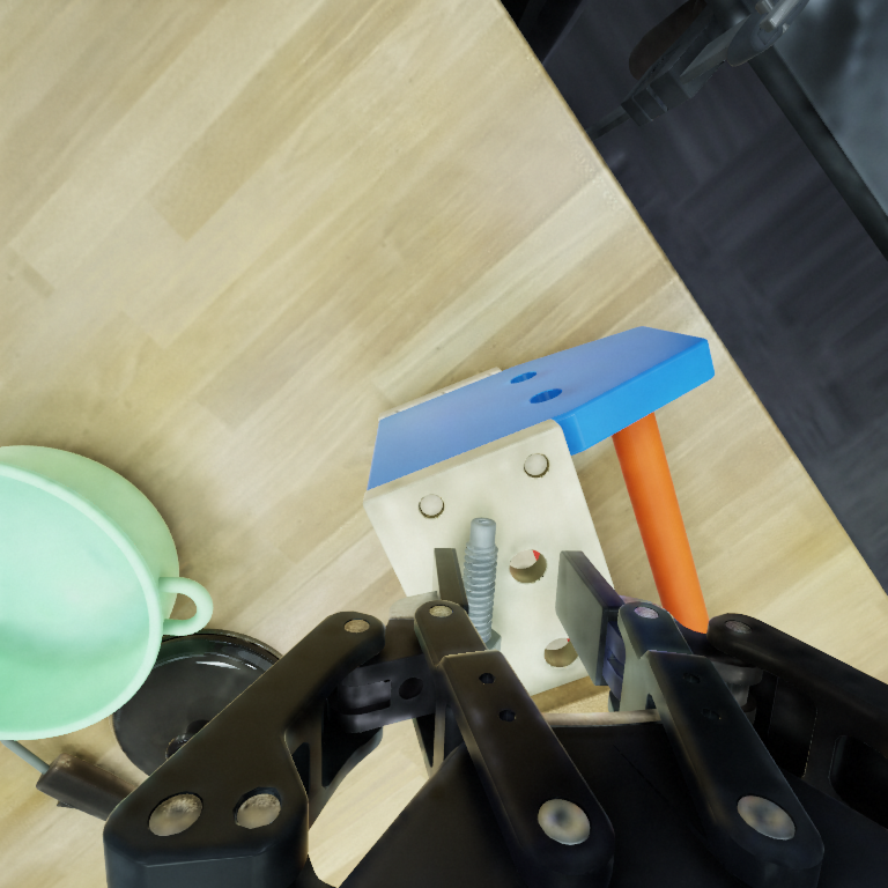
> For a straight-on approach to point (452,502), what lateral and vertical repositioning does the gripper need first? I need it in centimetres. Round it.
Left 2 centimeters and up 2 centimeters.
> For a straight-on approach to point (254,24), what lateral and vertical repositioning does the gripper need first? I need it in centimetres. Round it.
Left 10 centimeters and up 21 centimeters.
> Need depth of point (364,552) from the camera. I need it in centimetres. Round it.
About 31 centimeters.
> Along the gripper's pointing direction, how far is the fingertip plane from point (254,24)? I need it in centimetres. Round it.
About 11 centimeters.
> Quick one: is point (364,552) leftward of the tool tip? Reply YES or NO.
YES.
